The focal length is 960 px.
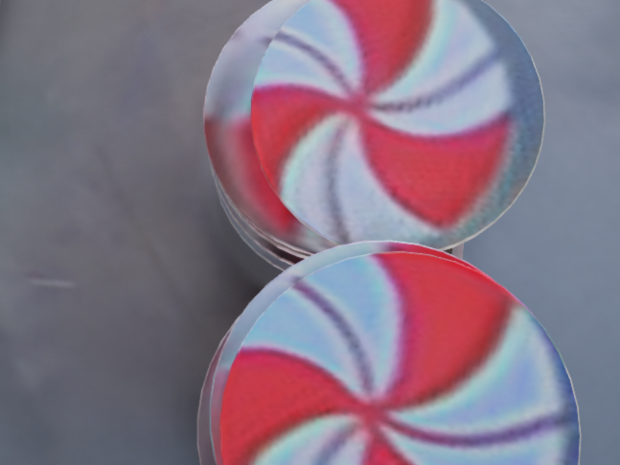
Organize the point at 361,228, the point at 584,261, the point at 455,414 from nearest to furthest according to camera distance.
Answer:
the point at 455,414, the point at 361,228, the point at 584,261

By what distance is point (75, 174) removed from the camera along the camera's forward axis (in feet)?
1.312

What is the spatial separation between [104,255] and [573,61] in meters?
0.214

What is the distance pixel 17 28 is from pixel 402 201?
20.0 cm

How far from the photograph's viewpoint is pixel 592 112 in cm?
40.5

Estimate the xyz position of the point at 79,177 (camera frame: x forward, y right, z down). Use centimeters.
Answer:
(40.0, -9.7, -2.3)

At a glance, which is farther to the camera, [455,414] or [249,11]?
[249,11]

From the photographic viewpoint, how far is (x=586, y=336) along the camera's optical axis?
0.389 m

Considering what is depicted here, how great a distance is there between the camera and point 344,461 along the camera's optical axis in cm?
26.2

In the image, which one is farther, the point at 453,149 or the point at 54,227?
the point at 54,227

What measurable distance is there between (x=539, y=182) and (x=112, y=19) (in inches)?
7.67

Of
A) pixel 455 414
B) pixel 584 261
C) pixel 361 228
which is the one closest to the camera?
pixel 455 414

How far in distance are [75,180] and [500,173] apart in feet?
0.594

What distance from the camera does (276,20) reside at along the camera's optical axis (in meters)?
0.334

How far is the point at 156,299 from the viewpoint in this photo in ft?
1.280

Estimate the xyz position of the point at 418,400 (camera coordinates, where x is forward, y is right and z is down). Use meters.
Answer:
(0.264, 0.030, 0.046)

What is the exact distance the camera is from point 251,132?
0.327 meters

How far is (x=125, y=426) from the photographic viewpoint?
0.381m

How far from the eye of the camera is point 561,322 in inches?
15.36

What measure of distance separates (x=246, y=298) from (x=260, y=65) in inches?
4.16

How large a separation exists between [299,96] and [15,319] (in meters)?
0.157

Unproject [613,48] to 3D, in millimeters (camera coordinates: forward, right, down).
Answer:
(410, 129, -78)

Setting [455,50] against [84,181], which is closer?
[455,50]
